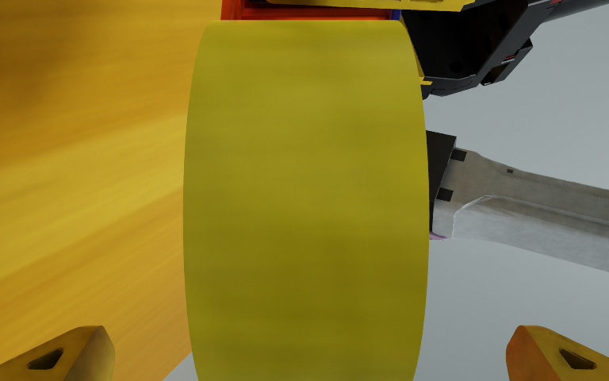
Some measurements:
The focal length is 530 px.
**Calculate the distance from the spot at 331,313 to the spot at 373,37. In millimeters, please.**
59 mm

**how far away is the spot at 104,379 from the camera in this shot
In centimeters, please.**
11.9 cm

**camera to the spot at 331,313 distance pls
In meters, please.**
0.100 m

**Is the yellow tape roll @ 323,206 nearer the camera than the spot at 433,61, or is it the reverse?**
The yellow tape roll @ 323,206

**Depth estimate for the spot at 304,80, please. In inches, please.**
4.1 in

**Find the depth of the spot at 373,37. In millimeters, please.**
114 mm

